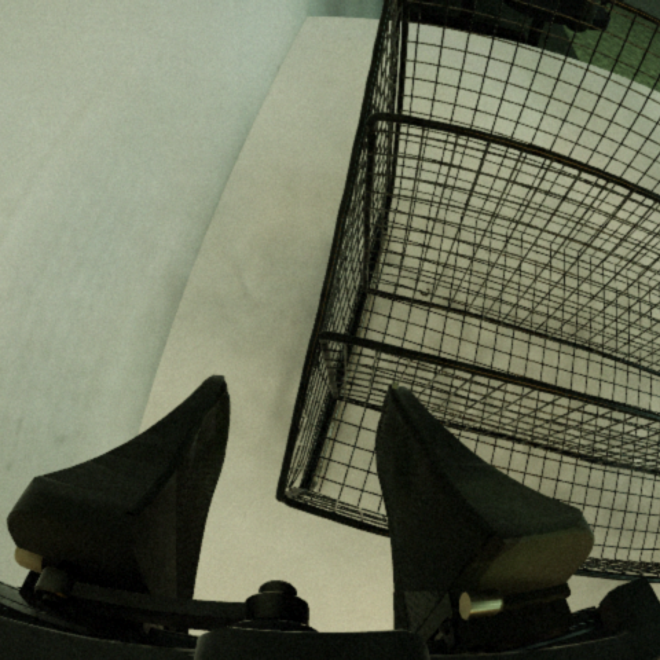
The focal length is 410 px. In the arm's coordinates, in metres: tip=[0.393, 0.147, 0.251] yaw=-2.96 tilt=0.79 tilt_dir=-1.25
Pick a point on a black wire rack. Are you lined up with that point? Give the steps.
Black wire rack: pixel (370, 278)
Where the gripper would land, going straight down: (331, 446)
Gap right in the image ≈ 0.026 m
Gap up in the image ≈ 0.111 m
Image right, in the arm's axes = (cos(yaw), sin(yaw)) = (cos(-2.96), sin(-2.96)) = (-0.984, -0.181)
Image up, in the arm's axes = (-sin(yaw), cos(yaw)) = (0.181, -0.984)
Move = gap right × image right + gap up × image up = 0.026 × (-0.984, -0.181) + 0.111 × (0.181, -0.984) = (-0.005, -0.114) m
Goal = tip + move = (0.393, 0.147) + (-0.005, -0.114) = (0.388, 0.033) m
Length of the move = √((-0.005)² + (-0.114)²) = 0.114 m
Lined up (within 0.02 m)? 0.114 ≥ 0.02, so no
